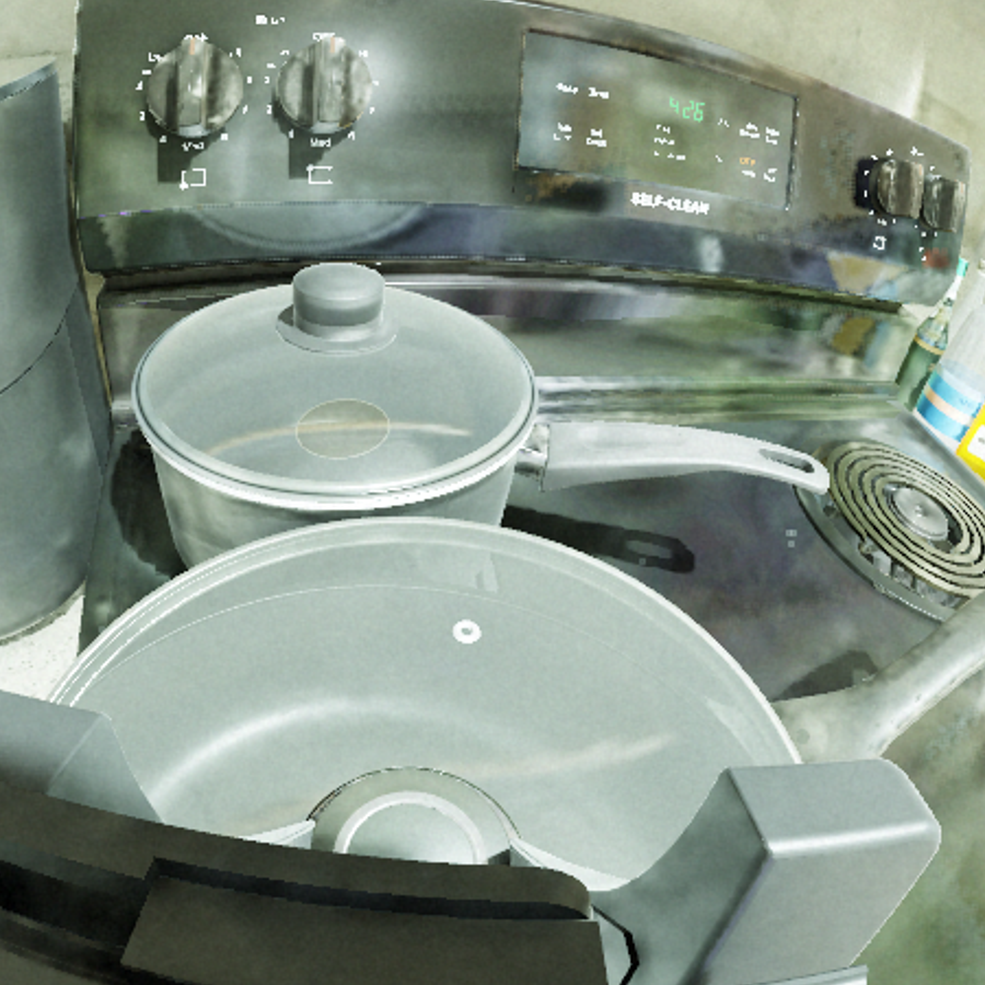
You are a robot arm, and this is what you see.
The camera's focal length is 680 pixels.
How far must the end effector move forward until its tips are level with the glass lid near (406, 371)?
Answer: 0.177 metres.
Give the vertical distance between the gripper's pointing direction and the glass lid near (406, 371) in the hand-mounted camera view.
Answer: 0.079 metres up.
